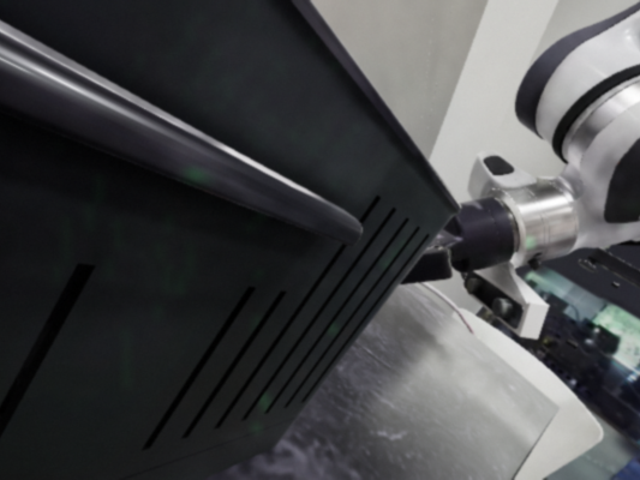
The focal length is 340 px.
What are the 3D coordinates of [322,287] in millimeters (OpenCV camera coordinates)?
(1, 12, 86)

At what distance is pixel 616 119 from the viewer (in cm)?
27.6

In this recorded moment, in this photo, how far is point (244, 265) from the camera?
6.2 cm

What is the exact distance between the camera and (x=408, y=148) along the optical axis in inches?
2.90

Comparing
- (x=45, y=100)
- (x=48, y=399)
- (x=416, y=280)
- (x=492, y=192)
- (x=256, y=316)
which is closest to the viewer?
(x=45, y=100)

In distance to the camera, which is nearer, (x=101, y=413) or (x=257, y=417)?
(x=101, y=413)

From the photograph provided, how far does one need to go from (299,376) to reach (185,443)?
3.7 centimetres

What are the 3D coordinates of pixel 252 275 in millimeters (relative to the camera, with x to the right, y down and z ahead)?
(-13, 7, 65)

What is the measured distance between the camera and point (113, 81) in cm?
3.4

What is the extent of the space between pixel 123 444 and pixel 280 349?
0.038 m

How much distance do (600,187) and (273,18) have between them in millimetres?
359

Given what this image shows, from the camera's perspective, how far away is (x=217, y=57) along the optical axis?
0.039 metres

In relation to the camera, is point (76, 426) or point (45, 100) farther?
point (76, 426)

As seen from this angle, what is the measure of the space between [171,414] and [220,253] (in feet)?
0.140

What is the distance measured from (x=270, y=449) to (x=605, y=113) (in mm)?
346

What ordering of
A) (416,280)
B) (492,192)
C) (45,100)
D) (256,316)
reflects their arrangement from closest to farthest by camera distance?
(45,100), (256,316), (416,280), (492,192)

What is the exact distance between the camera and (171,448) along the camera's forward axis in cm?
8.1

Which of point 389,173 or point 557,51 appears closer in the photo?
point 389,173

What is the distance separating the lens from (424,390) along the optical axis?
0.928 ft

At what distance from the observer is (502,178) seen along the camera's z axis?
1.192ft

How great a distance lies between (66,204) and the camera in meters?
0.037

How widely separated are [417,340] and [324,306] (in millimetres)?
347

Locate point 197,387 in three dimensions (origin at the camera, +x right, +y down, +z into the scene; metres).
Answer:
(-0.027, 0.032, 0.074)
